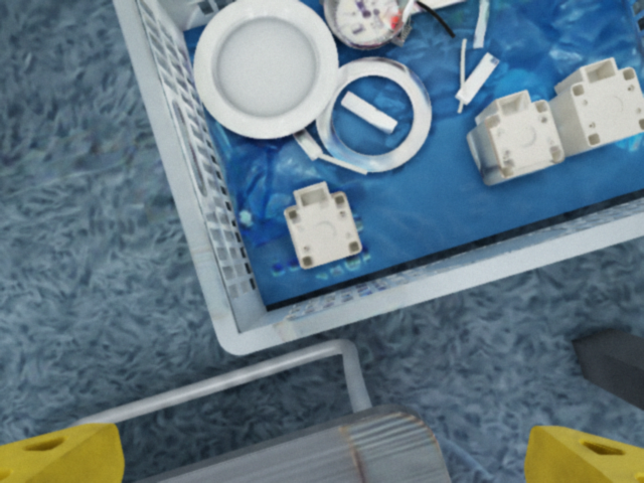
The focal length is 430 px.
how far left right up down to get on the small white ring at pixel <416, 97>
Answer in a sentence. Go 9.1 centimetres to the right and 6.5 centimetres up.
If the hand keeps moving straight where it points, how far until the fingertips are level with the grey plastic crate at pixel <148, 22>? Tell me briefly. The grey plastic crate at pixel <148, 22>: 33.4 centimetres.
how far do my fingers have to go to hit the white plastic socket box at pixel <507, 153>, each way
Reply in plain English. 16.6 centimetres to the right, 1.6 centimetres up and 33.4 centimetres forward from the fingertips.
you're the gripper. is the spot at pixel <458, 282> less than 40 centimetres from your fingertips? Yes
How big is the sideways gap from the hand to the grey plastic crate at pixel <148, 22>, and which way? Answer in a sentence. My estimate is 15.5 centimetres to the left.
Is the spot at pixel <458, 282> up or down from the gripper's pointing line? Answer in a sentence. In gripper coordinates, the vertical direction toward the spot at pixel <458, 282> is down.
